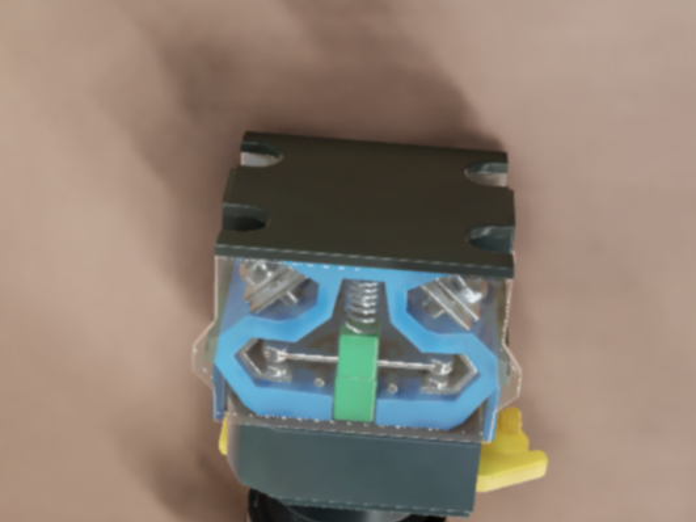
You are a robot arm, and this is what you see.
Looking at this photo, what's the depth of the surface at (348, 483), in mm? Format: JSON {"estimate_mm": 195}
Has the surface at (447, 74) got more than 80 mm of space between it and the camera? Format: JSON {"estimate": true}
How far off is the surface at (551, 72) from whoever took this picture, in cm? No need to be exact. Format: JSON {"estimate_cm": 20}
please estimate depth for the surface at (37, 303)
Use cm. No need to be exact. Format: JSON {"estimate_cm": 22}
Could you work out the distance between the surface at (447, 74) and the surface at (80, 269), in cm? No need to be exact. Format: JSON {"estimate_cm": 6}
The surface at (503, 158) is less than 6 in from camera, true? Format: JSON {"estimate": false}
